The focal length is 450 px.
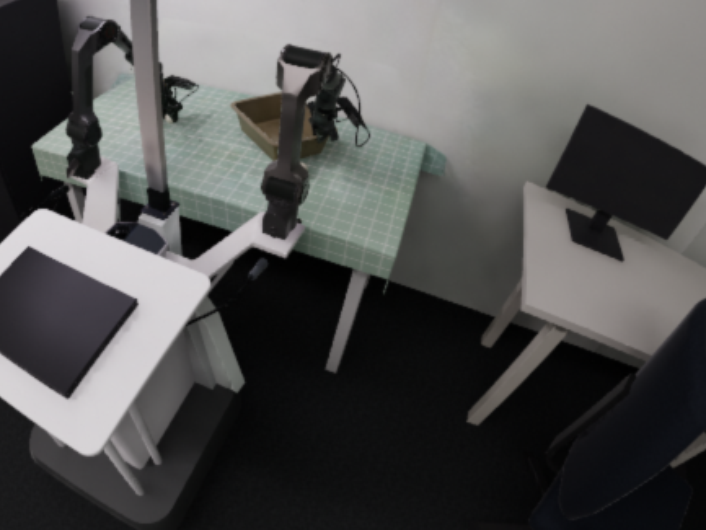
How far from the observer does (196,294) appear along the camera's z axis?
80.8 centimetres

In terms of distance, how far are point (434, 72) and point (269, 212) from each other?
77.0 cm

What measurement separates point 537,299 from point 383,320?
873 millimetres

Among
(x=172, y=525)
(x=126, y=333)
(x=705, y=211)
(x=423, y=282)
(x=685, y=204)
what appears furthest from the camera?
(x=423, y=282)

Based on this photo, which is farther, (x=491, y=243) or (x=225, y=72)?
(x=491, y=243)

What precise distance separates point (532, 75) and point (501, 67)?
102mm

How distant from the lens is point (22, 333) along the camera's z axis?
0.643 metres

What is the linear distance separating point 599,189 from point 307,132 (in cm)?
93.6

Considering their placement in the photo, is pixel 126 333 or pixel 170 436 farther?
pixel 170 436

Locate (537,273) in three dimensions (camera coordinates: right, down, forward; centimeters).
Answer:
(51.0, 2.0, 116.1)

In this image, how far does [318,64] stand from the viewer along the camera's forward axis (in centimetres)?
78.3

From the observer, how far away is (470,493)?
1.416 m

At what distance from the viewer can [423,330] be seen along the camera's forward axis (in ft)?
6.171

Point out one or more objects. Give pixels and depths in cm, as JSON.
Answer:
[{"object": "monitor", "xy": [602, 149], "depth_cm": 112.2}]

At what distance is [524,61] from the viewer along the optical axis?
1221 millimetres

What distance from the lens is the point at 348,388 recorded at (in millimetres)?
1625

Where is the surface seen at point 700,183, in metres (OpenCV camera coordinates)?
(1.082, -0.258, 1.077)

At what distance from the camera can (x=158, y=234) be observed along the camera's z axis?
3.205 ft
